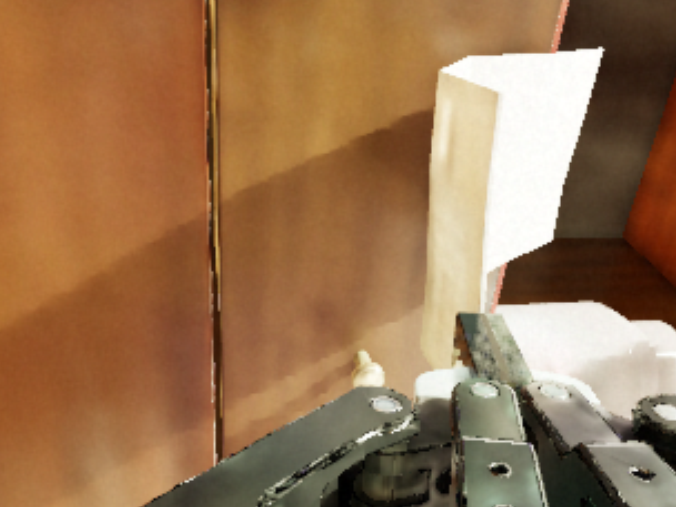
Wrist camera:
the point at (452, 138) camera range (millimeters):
174
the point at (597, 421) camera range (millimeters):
112
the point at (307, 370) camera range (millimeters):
302
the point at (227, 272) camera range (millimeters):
269
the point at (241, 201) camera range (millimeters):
255
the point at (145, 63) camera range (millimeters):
225
